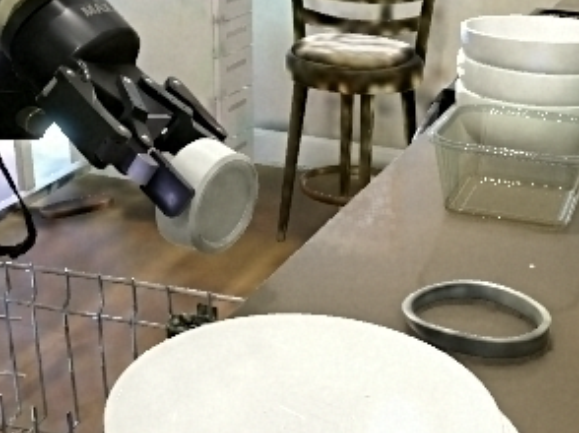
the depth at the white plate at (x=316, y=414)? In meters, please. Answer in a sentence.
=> The white plate at (x=316, y=414) appears at a camera distance of 0.519 meters.
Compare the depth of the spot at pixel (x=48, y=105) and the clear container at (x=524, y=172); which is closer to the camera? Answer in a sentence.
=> Of the spot at pixel (x=48, y=105) and the clear container at (x=524, y=172), the lower depth value goes to the spot at pixel (x=48, y=105).
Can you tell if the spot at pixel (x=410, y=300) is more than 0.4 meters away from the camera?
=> yes
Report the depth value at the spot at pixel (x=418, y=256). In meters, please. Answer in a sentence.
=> The spot at pixel (x=418, y=256) sits 0.787 meters from the camera.
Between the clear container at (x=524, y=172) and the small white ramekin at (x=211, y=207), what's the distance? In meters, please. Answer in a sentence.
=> The clear container at (x=524, y=172) and the small white ramekin at (x=211, y=207) sit about 0.302 meters from each other.
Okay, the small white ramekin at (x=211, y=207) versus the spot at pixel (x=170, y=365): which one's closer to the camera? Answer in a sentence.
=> The nearer to the camera, of the small white ramekin at (x=211, y=207) and the spot at pixel (x=170, y=365), is the spot at pixel (x=170, y=365).
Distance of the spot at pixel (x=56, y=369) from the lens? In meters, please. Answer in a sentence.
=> From the look of it, the spot at pixel (x=56, y=369) is 2.430 meters from the camera.
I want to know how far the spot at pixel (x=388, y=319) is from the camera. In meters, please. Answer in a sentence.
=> From where the picture was taken, the spot at pixel (x=388, y=319) is about 0.684 meters away.
